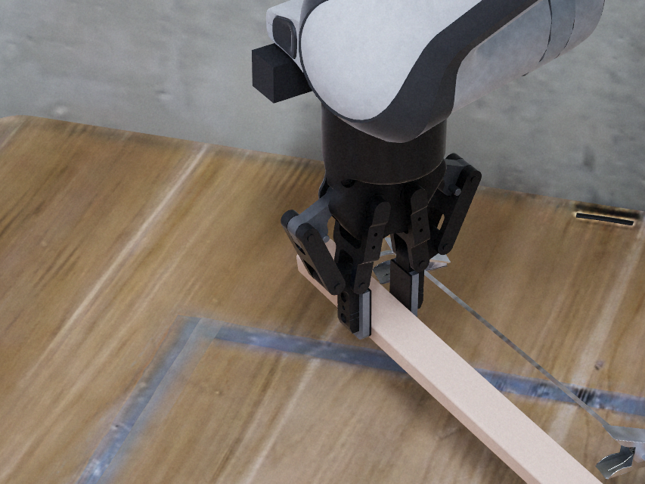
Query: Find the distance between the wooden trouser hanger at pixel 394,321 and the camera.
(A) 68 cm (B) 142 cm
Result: B
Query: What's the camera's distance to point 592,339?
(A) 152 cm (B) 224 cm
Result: A
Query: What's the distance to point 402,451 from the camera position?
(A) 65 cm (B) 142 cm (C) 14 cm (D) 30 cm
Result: B
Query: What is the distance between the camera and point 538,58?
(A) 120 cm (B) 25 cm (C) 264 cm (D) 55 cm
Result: A
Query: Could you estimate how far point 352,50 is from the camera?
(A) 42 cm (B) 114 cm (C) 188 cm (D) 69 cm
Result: B
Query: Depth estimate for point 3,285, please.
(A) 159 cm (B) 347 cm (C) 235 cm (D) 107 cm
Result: A
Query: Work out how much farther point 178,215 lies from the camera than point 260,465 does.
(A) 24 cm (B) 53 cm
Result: A
